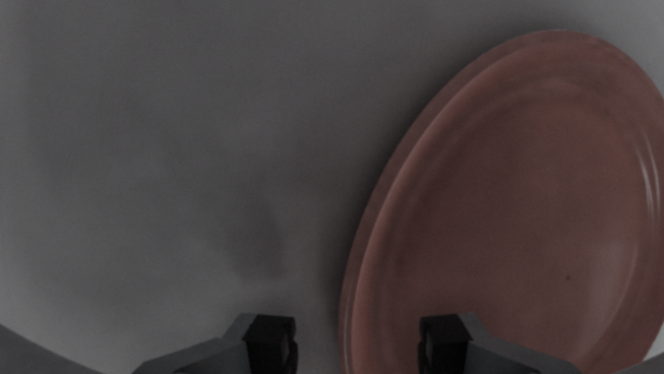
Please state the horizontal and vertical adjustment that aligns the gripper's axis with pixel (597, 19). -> You point straight at pixel (597, 19) after moving 12.3cm right and 12.3cm up.
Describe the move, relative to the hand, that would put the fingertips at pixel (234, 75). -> In the tool frame, pixel (234, 75) is offset from the fingertips by 3.9cm left, 7.6cm up and 1.7cm forward.
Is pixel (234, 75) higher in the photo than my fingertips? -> Yes.
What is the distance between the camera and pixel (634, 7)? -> From the viewpoint of this photo, pixel (634, 7) is 13.7cm away.
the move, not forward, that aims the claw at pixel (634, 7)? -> To line the gripper up with pixel (634, 7), it should move 16.9cm right and 14.5cm up.
